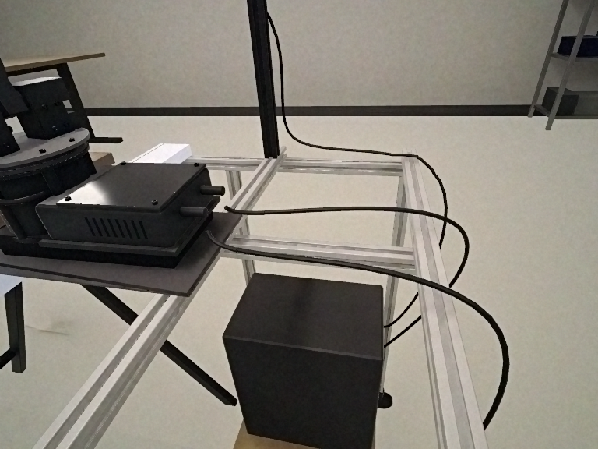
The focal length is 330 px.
Query: Now determine: the spot at pixel (324, 330) or the spot at pixel (48, 259), which is farther from the camera?
Result: spot at pixel (324, 330)
Query: Tell me if the spot at pixel (340, 448) is beyond 28 cm from the camera. Yes or no?
Result: Yes.
Query: The spot at pixel (144, 247) from the spot at pixel (324, 330), distance (centimetres)?
Result: 33.0
Query: Compute the depth of the spot at pixel (310, 383) in camera coordinates. (in centimetres)
Result: 53.4
Query: How far away does the spot at pixel (144, 247) sit from the point where this was shot (centimetres)?
Result: 27.5
Query: From the camera, how far is the spot at pixel (184, 291) (centimetres)?
Result: 26.0
Query: Work out how far the spot at pixel (340, 448) is from the spot at pixel (184, 291). (in centimetres)
Result: 54.8
